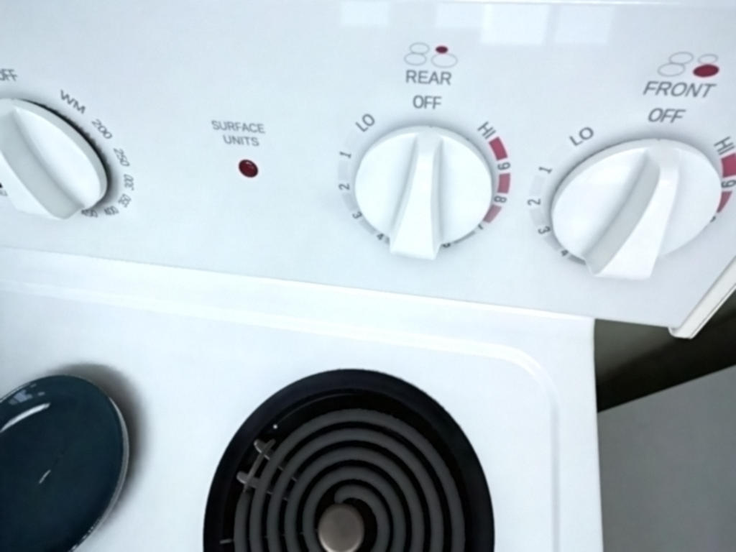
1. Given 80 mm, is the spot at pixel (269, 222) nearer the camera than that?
no
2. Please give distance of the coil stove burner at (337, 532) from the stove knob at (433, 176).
235 mm
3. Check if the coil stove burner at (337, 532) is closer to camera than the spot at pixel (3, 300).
yes
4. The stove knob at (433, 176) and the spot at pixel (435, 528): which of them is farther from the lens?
the spot at pixel (435, 528)
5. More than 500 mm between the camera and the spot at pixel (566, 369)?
no
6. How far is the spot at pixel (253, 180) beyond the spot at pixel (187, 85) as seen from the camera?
25 mm
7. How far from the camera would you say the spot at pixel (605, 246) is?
151 mm
